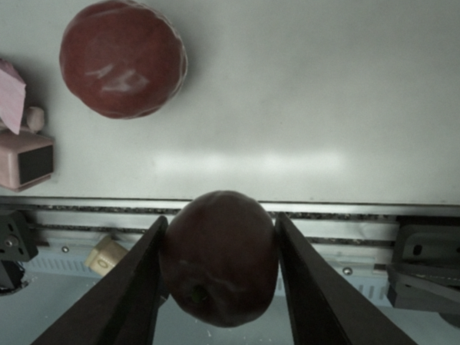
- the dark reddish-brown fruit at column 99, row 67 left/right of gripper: Left
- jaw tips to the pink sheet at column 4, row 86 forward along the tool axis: 10.7 centimetres
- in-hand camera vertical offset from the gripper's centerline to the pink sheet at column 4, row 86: 4.4 centimetres up
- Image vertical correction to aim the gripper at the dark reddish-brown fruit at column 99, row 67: Up
